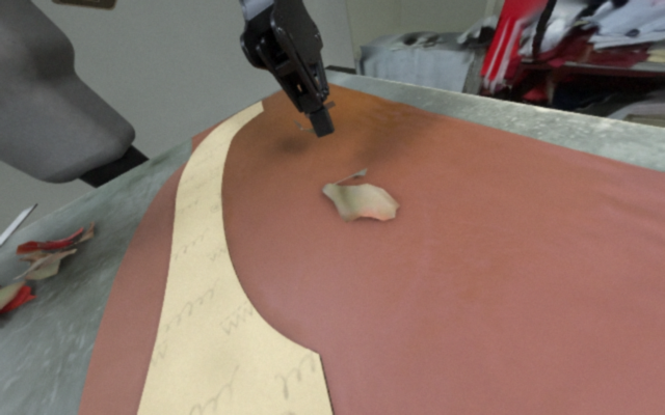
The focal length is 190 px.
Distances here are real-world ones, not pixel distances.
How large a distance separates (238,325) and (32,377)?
0.190m

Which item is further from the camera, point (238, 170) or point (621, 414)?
point (238, 170)

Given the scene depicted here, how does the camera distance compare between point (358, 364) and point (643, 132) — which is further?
point (643, 132)

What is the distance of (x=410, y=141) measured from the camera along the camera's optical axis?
0.684 feet

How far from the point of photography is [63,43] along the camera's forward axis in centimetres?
37.1

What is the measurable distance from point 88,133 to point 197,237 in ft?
1.388

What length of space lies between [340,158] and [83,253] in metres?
0.353

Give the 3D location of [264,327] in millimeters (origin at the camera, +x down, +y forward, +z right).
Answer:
(81, 131, -46)

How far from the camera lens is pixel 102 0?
0.508 feet

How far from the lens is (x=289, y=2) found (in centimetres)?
12.1

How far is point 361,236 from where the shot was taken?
15.5 cm

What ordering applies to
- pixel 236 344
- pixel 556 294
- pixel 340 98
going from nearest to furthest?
pixel 556 294 → pixel 236 344 → pixel 340 98

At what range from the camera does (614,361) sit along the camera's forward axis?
0.274 feet

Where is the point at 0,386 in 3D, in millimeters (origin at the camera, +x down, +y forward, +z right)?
(150, 162, -277)

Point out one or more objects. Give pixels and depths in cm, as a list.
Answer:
- curled scrap (357, 201): 16.7 cm

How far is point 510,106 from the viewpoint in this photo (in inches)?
7.94

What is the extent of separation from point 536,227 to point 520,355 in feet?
0.254

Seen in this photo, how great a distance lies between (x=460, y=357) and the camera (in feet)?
0.319
